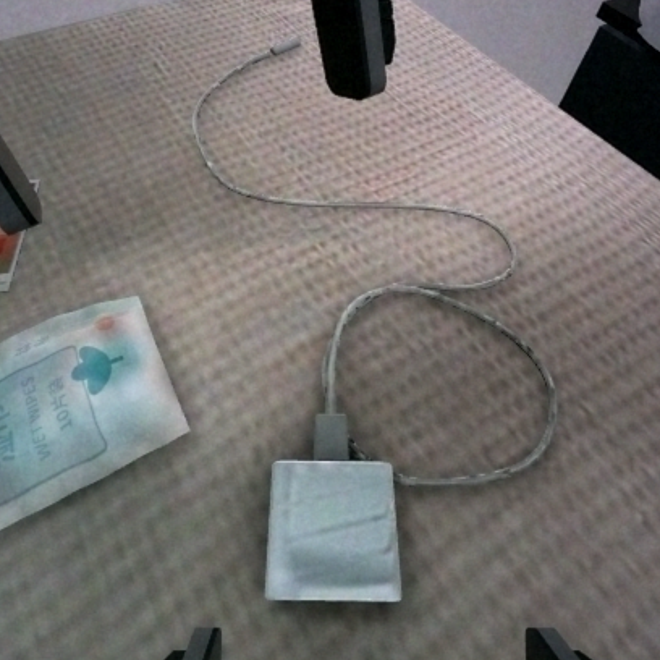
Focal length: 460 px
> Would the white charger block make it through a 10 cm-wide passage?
yes
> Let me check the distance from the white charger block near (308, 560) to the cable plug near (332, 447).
roughly 4.7 cm
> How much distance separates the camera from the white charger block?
roughly 17.5 cm
